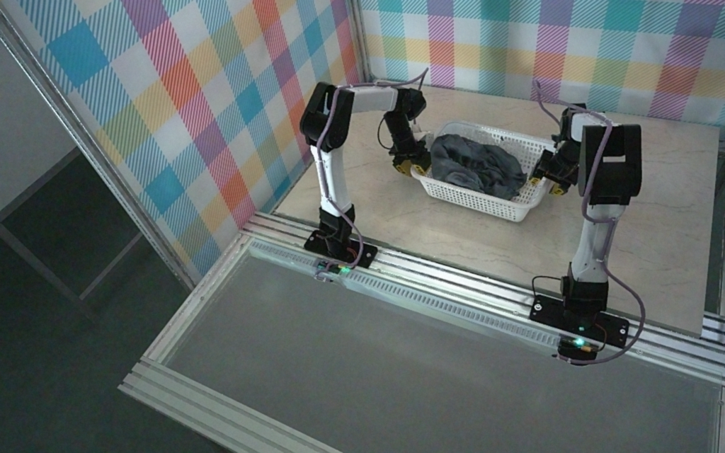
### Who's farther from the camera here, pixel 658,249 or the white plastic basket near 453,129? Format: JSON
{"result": "white plastic basket near 453,129"}

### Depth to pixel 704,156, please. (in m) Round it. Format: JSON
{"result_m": 1.4}

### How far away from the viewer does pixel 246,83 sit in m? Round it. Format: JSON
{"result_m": 1.3}

